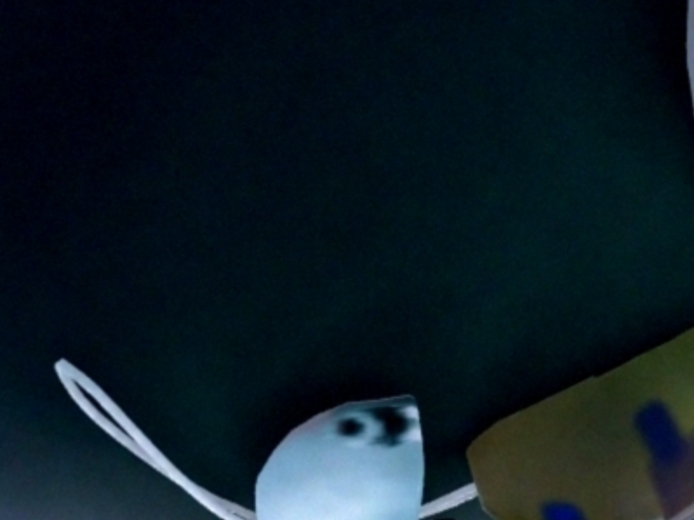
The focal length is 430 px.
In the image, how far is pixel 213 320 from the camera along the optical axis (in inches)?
3.41

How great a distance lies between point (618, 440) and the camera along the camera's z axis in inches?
3.01

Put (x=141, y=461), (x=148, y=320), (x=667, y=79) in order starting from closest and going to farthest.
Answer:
(x=667, y=79)
(x=148, y=320)
(x=141, y=461)

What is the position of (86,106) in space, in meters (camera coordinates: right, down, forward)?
(-0.048, -0.029, 0.067)

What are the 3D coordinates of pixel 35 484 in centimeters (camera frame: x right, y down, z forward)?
(-12.0, 8.2, 11.8)

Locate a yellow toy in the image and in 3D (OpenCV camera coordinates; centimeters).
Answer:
(635, 465), at (6.2, 4.3, 7.0)

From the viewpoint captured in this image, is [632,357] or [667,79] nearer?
[667,79]

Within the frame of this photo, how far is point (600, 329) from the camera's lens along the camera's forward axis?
0.291ft

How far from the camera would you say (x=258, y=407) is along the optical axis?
9.7 centimetres

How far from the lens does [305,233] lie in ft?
0.258

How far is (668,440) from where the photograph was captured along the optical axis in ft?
0.232

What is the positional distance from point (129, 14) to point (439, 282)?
77 mm

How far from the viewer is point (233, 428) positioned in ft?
0.329

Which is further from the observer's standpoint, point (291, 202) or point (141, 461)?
point (141, 461)

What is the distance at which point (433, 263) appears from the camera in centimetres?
8.1

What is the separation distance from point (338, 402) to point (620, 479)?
0.067 metres

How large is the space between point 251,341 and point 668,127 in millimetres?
99

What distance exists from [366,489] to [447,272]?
0.145ft
